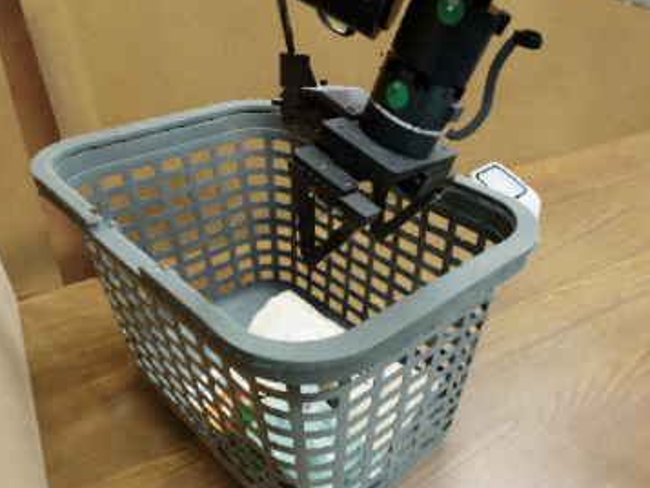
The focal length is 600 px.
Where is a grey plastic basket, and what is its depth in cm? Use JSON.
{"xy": [204, 330], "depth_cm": 39.3}
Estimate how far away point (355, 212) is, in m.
0.389
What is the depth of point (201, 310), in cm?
39.5
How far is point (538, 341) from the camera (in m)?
0.825
